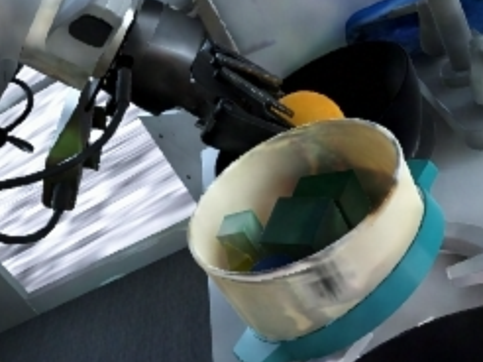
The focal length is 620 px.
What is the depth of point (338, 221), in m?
0.341
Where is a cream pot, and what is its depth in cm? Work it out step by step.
Pixel: (277, 300)
Edges: (222, 291), (400, 149)
Span in the image = sqrt((400 - 222)^2 + (291 - 149)^2) = 228 px
Real span ≈ 12.1 cm
Distance = focal length * real span / span in the image = 620 * 12.1 / 228 = 32.9 cm
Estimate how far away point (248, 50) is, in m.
0.577
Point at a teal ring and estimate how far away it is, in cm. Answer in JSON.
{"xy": [415, 264], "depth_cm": 29.9}
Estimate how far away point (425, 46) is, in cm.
49.4
